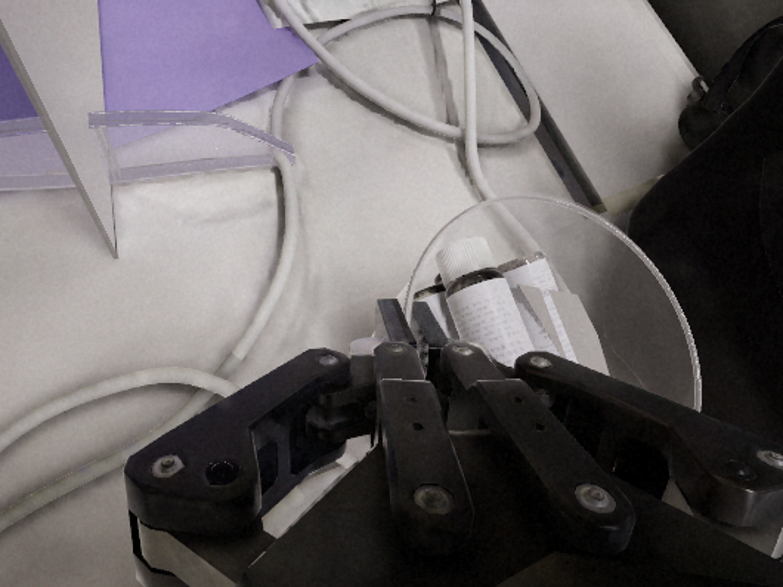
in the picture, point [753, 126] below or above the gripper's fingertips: above
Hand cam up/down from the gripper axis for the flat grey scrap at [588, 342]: down
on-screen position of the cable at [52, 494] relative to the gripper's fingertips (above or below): below
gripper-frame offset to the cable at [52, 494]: left: 15.4 cm; down: 9.6 cm; forward: 2.8 cm
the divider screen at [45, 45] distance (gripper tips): 16.0 cm
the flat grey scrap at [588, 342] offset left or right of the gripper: right: 8.3 cm
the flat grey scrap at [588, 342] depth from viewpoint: 20.1 cm
